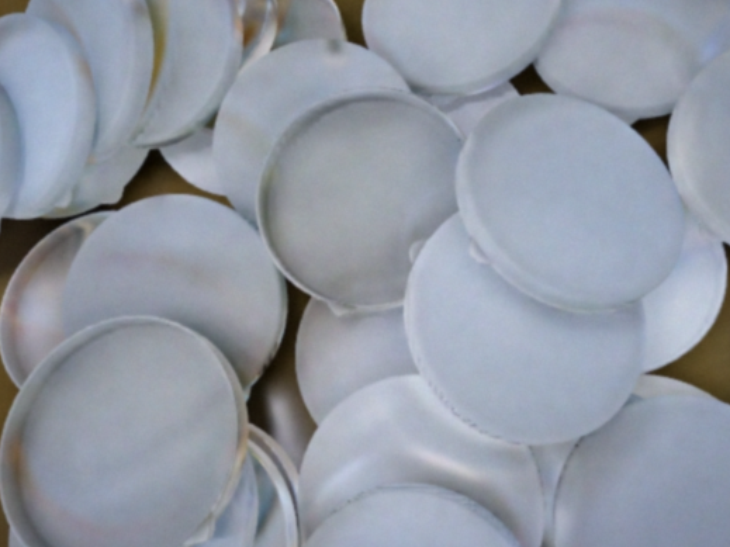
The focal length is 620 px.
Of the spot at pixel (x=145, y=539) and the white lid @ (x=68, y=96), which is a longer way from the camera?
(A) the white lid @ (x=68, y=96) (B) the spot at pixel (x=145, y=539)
A
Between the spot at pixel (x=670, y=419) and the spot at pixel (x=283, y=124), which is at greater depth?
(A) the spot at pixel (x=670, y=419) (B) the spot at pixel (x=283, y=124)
B
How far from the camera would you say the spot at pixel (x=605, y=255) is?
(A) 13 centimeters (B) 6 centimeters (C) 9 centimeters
A
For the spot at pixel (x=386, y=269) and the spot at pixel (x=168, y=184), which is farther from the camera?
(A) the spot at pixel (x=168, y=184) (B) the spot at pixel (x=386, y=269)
A
